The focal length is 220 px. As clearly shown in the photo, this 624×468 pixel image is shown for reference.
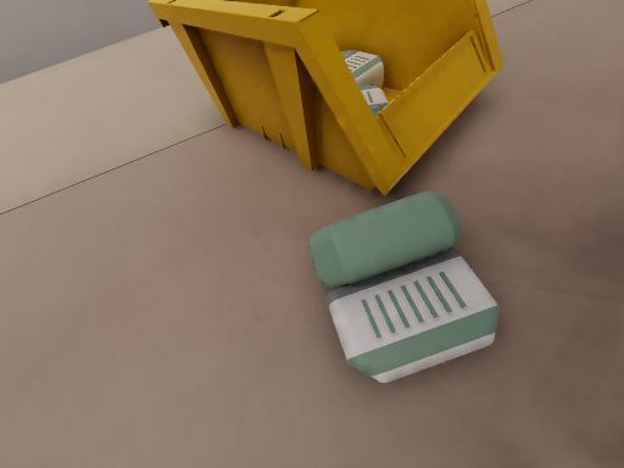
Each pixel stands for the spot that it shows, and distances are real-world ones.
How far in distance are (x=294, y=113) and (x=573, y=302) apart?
140 millimetres

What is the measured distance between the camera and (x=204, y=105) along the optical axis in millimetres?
213

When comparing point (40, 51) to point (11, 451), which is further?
point (40, 51)

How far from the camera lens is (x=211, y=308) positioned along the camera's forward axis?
105 millimetres

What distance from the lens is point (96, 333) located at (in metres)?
0.11

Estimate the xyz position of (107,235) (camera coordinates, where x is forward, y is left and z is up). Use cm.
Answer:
(14.1, 13.0, -0.1)

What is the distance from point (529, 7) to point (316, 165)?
0.902ft

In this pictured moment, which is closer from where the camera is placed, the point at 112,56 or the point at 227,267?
the point at 227,267

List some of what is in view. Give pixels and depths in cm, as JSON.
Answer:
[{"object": "case", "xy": [391, 323], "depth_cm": 7.1}]

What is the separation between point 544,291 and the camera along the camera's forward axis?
0.09 meters

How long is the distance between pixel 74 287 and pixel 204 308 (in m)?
0.08

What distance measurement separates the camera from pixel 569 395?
72mm

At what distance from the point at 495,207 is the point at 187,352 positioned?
16.0 centimetres

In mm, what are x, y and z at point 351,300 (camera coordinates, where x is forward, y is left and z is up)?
(77, -14, -23)

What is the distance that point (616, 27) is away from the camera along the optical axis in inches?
6.78

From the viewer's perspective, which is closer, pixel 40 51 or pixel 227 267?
pixel 227 267

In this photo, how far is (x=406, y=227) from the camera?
6.8 cm

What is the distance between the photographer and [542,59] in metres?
0.17
